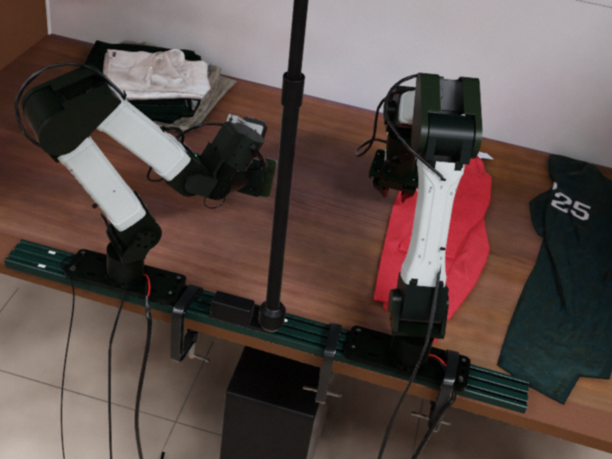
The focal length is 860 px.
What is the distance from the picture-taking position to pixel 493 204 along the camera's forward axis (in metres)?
1.81

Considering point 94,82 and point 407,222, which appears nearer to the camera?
point 94,82

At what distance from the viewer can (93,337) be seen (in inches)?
93.86

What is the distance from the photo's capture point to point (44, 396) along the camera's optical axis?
220.8cm

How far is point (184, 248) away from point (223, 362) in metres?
0.85

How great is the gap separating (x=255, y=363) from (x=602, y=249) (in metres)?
0.74

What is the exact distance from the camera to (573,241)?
173.8cm

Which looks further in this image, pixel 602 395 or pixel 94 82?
pixel 602 395

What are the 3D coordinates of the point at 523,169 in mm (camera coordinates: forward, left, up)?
(1923, -477, 132)

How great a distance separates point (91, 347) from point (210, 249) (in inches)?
35.92

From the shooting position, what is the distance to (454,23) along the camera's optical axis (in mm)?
1864

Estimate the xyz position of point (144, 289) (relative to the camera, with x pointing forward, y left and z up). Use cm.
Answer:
(144.9, 27.2, -10.2)

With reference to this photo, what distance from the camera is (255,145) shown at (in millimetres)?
1398

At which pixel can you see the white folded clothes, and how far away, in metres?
(170, 76), 1.926 metres

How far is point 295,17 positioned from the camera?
1061 millimetres

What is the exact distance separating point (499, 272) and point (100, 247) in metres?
0.74

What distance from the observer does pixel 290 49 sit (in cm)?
109.3

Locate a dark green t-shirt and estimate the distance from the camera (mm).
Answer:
[586, 268], 1677 mm

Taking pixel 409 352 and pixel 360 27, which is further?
pixel 360 27
